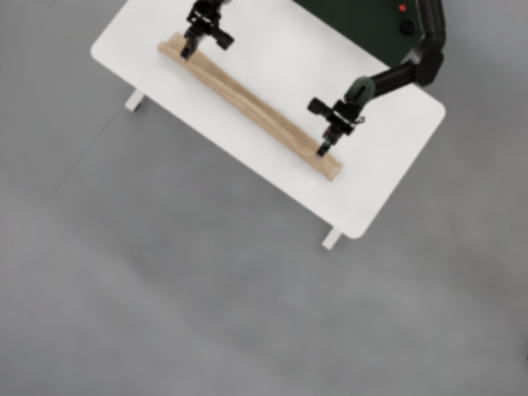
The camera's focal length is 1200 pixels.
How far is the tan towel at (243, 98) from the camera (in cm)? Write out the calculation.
Real span ≈ 78.9 cm
Endpoints: (167, 41), (339, 170)
Span in pixels = √((339 - 167)² + (170 - 41)²) = 215 px
Depth = focal length × real span / span in pixels = 1200 × 78.9 / 215 = 440.4 cm
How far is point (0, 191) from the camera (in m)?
4.981
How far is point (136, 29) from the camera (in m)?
4.361
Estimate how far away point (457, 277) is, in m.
5.089
